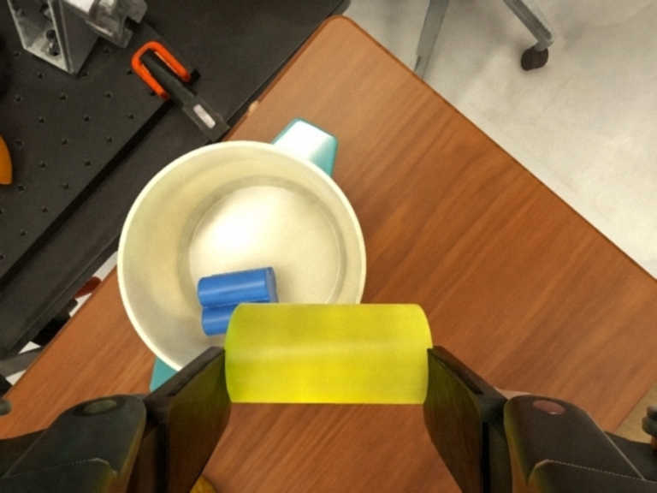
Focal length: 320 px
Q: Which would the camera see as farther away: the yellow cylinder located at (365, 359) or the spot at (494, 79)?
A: The spot at (494, 79)
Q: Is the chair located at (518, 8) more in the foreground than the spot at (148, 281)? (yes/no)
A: No
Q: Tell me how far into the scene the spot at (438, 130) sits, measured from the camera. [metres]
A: About 0.221m
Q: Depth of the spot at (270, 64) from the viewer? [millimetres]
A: About 265mm
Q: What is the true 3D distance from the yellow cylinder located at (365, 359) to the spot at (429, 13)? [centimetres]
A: About 99.1cm
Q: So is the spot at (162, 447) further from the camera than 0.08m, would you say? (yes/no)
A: No
